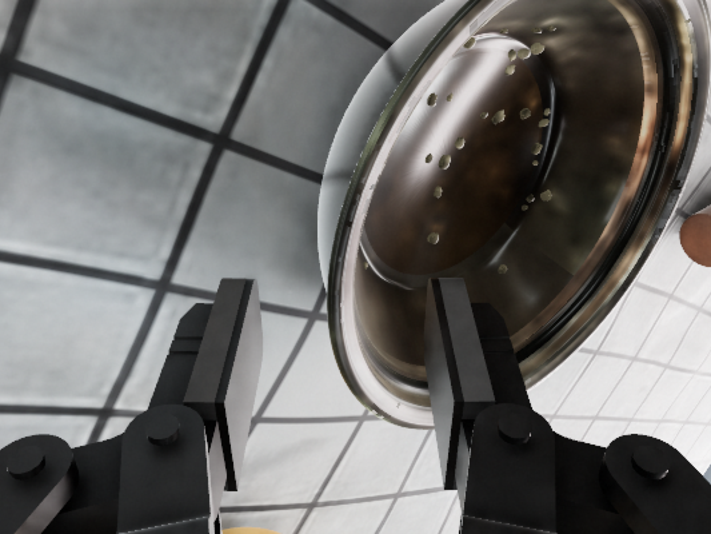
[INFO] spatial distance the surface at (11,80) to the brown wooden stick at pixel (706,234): 290 millimetres
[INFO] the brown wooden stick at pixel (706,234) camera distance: 312 millimetres
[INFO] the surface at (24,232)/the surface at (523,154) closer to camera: the surface at (24,232)
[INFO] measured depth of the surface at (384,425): 253 millimetres
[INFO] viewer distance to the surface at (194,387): 113 millimetres
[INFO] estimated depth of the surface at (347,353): 154 millimetres
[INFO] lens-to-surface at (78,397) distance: 168 millimetres
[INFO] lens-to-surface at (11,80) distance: 126 millimetres
